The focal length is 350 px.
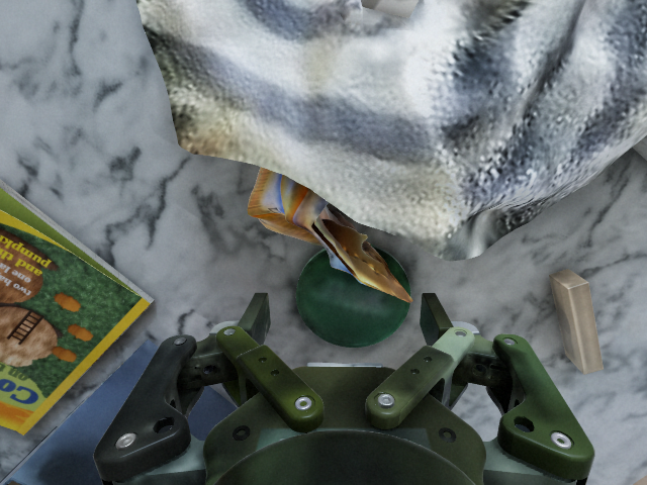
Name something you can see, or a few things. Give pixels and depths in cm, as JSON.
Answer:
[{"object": "wooden block", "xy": [564, 289], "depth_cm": 23.2}]

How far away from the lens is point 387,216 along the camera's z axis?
159 millimetres

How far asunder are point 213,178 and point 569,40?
8.53 inches

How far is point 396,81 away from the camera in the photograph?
0.145 metres

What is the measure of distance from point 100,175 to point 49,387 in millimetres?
191

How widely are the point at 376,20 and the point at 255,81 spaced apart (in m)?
0.063

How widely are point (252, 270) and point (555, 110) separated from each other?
0.214 metres

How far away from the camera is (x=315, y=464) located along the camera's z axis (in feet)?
0.221

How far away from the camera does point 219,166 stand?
24.2cm

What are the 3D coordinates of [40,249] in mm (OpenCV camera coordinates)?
(-194, 4, 253)

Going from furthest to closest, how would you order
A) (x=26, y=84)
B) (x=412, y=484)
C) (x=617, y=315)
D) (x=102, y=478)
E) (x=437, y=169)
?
(x=617, y=315) → (x=26, y=84) → (x=437, y=169) → (x=102, y=478) → (x=412, y=484)

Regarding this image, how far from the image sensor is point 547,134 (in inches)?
6.52

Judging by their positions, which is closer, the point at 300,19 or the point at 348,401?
the point at 348,401

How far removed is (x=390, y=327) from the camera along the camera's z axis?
26.7cm

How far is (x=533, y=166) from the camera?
163 mm

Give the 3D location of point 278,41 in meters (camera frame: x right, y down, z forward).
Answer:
(-0.022, -0.099, 0.174)

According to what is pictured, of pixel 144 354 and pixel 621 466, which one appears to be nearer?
pixel 144 354

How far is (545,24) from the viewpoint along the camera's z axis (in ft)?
0.484
